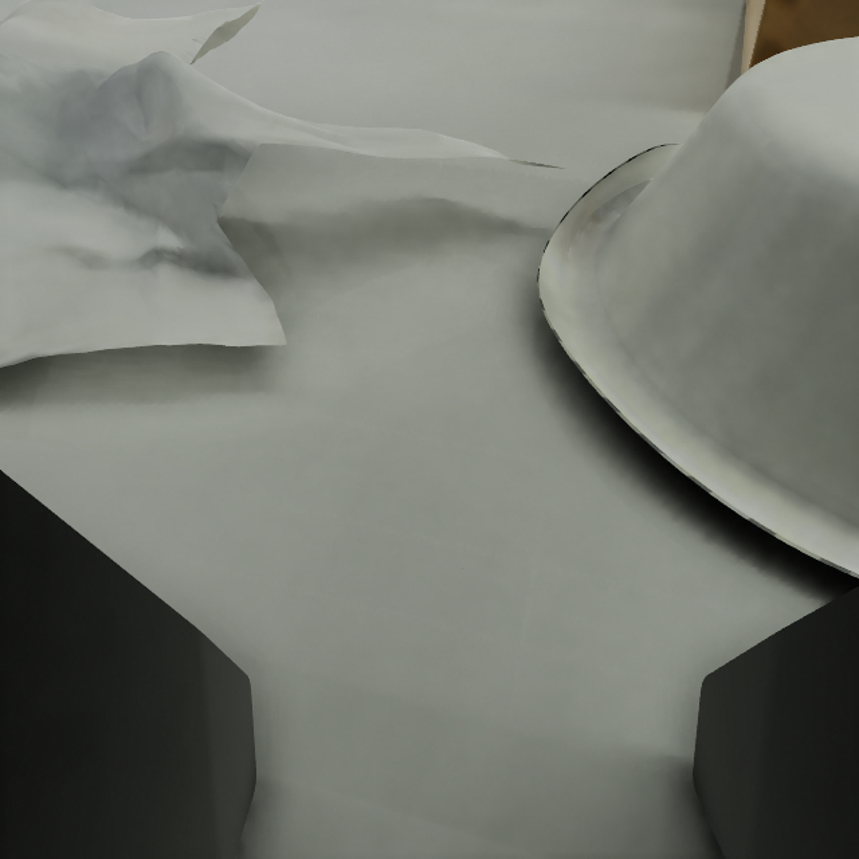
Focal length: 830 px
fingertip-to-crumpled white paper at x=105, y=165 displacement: Left 0.060 m / up 0.053 m / forward 0.084 m
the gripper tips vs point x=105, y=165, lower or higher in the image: Lower
